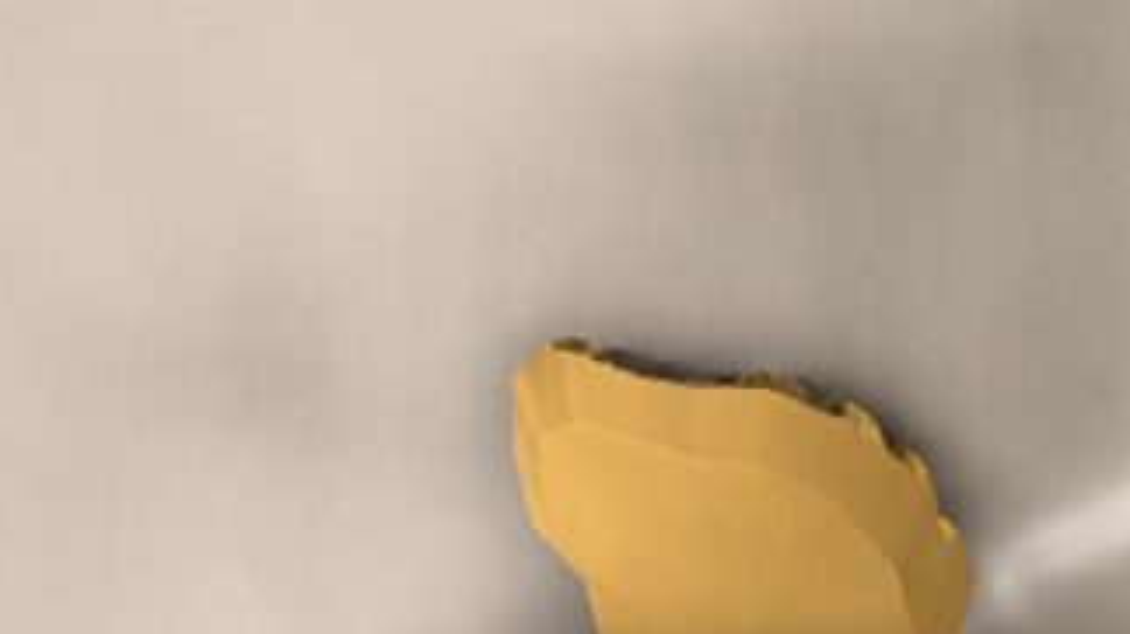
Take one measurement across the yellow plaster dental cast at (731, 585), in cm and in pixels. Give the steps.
Physical size ≈ 3.4 cm
Endpoints: (599, 630), (940, 515)
Apparent size = √((940 - 599)² + (630 - 515)²) = 360 px
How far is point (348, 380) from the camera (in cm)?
10.4
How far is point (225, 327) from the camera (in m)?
0.102
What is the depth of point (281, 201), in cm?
9.5
